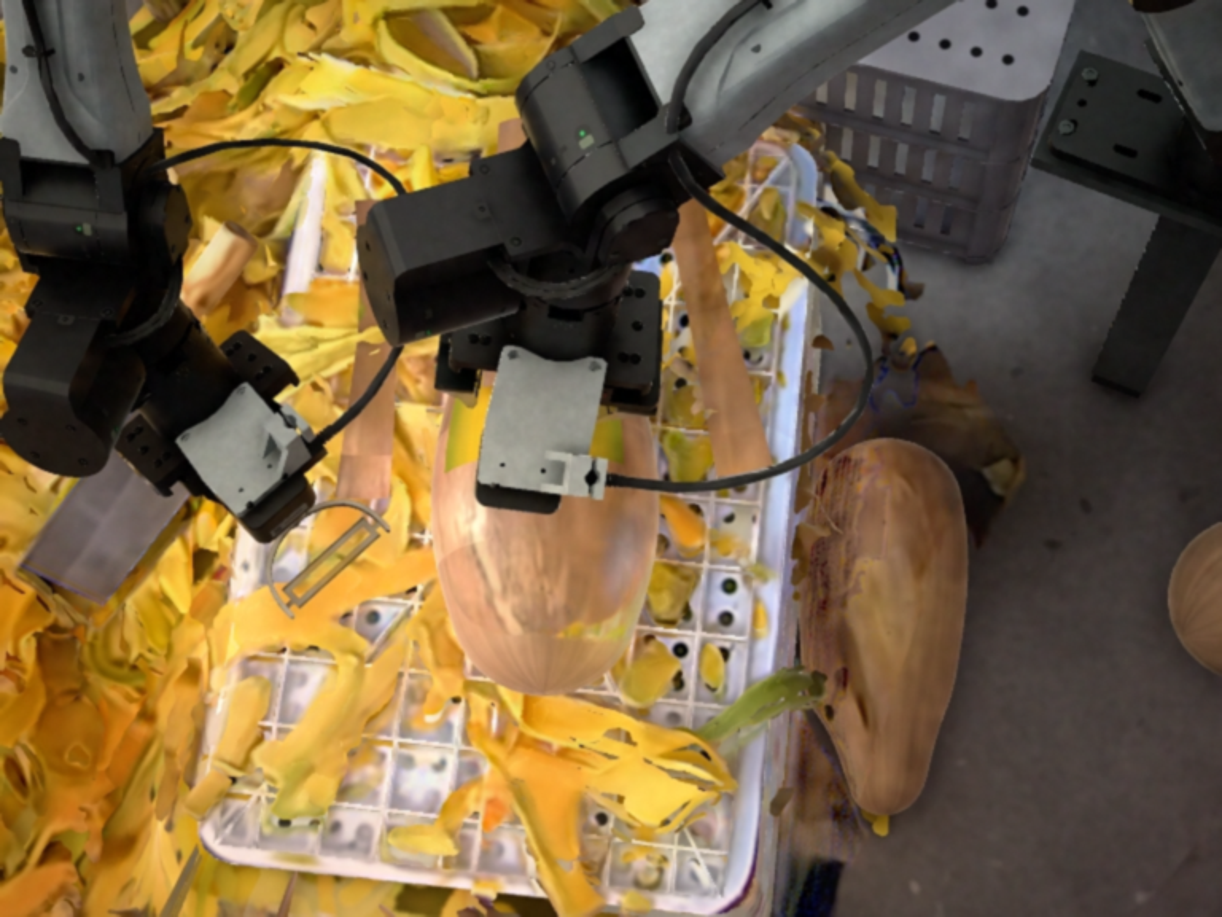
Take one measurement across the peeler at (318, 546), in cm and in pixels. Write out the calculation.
Real size ≈ 7.7 cm
Endpoints: (270, 591), (365, 505)
Size in pixels = √((365 - 270)² + (591 - 505)²) = 128 px
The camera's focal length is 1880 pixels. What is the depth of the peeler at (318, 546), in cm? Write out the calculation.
Distance = focal length × real size / size in pixels = 1880 × 7.7 / 128 = 113.1 cm
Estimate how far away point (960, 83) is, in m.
1.246
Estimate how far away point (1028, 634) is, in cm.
140.1
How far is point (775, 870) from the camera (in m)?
1.371
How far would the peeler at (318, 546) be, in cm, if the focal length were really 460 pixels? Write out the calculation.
Distance = focal length × real size / size in pixels = 460 × 7.7 / 128 = 27.7 cm
